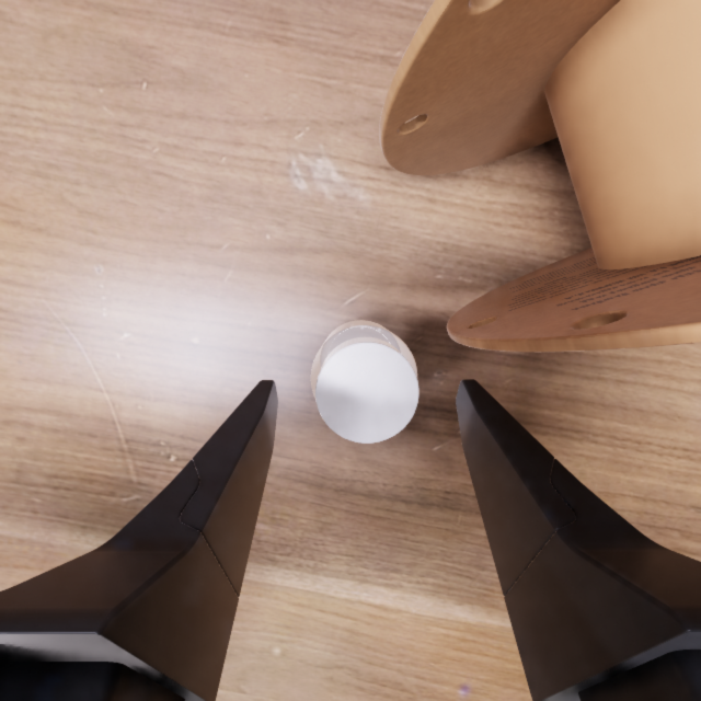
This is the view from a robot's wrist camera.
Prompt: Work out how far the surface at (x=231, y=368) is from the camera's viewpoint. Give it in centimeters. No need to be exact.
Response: That's 21 centimeters.

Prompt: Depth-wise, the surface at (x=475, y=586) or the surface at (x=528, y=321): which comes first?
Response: Pretty sure it's the surface at (x=528, y=321).

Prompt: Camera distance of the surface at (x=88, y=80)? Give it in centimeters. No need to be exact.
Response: Estimated at 19 centimeters.

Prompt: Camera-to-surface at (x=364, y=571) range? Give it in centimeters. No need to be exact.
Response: Close to 23 centimeters.

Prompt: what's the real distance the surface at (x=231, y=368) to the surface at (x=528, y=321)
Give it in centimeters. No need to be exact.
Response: Roughly 16 centimeters.

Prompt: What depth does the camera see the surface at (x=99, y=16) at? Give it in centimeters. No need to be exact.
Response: About 19 centimeters.

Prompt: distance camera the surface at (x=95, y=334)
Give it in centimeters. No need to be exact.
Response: Roughly 21 centimeters.

